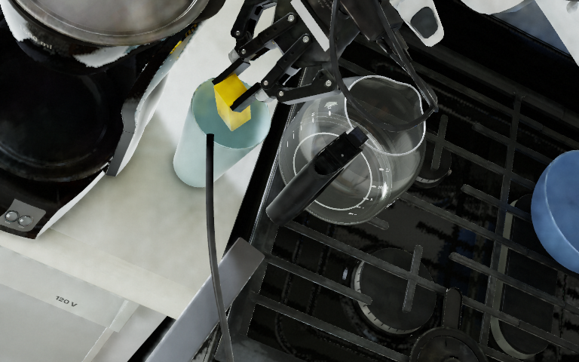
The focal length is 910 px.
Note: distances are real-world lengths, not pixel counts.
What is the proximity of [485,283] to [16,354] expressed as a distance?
2.235 feet

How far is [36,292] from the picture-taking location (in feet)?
3.61

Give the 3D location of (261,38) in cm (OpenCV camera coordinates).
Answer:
(-2.7, -13.6, 87.3)

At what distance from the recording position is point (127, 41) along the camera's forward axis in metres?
0.73

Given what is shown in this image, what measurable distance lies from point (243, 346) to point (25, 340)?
1.513ft

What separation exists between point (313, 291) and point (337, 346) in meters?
0.07

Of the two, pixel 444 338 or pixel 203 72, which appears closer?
pixel 444 338

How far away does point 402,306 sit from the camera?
42.84 inches

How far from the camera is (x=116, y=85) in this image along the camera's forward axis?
101.3 cm

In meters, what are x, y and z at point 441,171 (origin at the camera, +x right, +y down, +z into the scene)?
(0.200, -0.012, 1.201)

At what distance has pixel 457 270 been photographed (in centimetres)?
117.4

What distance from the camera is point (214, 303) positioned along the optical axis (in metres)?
0.58

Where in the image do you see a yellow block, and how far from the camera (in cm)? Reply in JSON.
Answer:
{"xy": [225, 90], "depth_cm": 89.3}

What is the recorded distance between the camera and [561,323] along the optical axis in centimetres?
119.6

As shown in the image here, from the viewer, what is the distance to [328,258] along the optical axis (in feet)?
3.63

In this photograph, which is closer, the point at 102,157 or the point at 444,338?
the point at 102,157

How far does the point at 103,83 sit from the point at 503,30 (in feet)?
1.84

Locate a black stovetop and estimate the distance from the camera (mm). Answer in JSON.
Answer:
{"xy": [534, 332], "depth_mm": 1099}

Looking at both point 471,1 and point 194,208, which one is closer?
point 471,1
